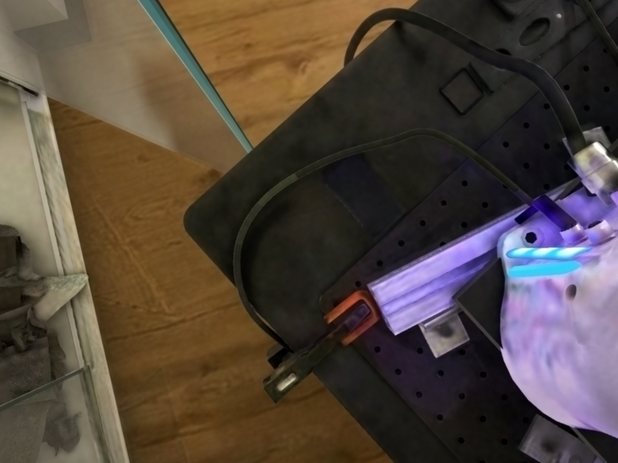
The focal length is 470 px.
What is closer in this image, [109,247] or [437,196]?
[437,196]

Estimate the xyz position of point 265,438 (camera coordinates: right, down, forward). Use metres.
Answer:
(-0.101, 0.488, 1.144)

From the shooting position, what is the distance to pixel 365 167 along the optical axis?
0.420 m

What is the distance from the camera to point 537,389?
1.051 ft

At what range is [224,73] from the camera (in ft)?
3.907

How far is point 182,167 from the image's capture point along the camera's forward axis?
118.2cm

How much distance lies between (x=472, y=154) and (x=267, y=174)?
0.176 metres

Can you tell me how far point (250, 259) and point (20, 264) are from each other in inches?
35.66

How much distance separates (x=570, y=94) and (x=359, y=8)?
2.980 ft

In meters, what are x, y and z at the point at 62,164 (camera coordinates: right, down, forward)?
(-0.604, -0.165, 1.190)

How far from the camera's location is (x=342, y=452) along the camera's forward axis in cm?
113.7

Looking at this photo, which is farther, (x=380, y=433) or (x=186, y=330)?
(x=186, y=330)

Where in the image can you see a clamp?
(296, 369)

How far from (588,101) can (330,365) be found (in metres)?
0.324

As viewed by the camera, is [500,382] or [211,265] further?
[211,265]

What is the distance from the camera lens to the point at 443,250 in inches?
14.36

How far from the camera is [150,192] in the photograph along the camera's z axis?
118.1 cm

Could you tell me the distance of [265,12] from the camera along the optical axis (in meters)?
1.196

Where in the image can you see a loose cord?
(403, 135)
